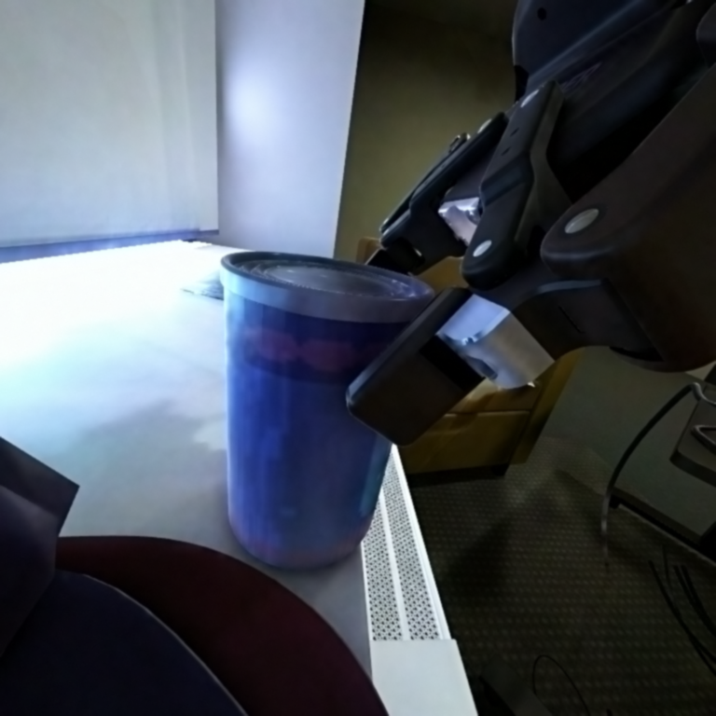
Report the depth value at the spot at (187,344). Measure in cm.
Approximately 28.9 cm.
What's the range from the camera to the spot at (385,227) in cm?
Approximately 15.9 cm.
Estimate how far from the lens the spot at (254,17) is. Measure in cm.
Approximately 73.7 cm.
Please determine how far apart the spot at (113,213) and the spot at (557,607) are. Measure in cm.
Approximately 141.1 cm.
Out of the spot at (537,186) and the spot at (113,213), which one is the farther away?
The spot at (113,213).
